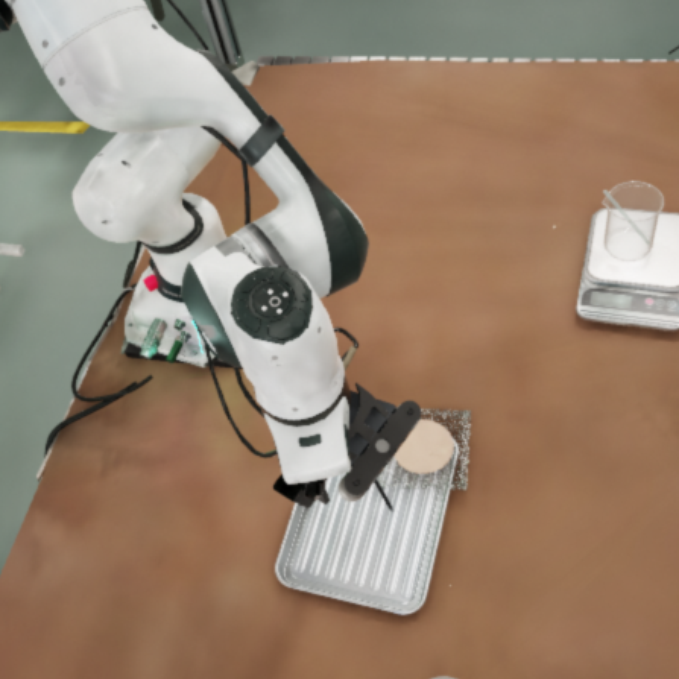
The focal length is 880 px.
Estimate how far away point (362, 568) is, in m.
1.138
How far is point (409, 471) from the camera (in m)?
1.206
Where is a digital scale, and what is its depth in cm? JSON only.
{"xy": [658, 306], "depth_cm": 125.4}
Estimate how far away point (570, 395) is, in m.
1.228
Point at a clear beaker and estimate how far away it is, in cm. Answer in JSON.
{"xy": [625, 239], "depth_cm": 124.8}
